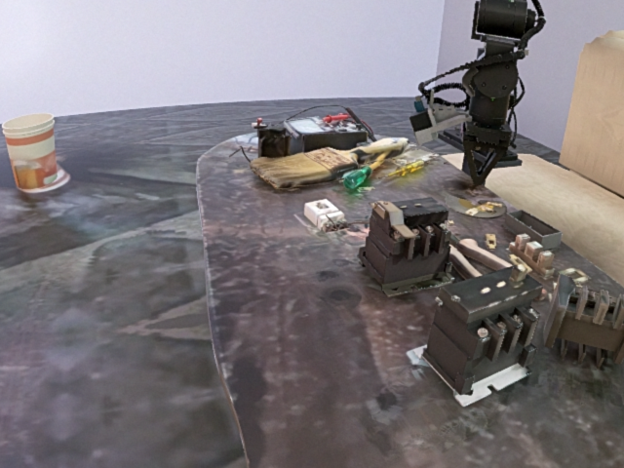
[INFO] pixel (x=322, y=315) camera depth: 0.454 m
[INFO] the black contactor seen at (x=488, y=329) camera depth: 0.330 m
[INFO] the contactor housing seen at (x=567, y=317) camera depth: 0.370 m
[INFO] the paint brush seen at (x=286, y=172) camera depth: 0.723 m
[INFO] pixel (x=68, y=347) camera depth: 1.093 m
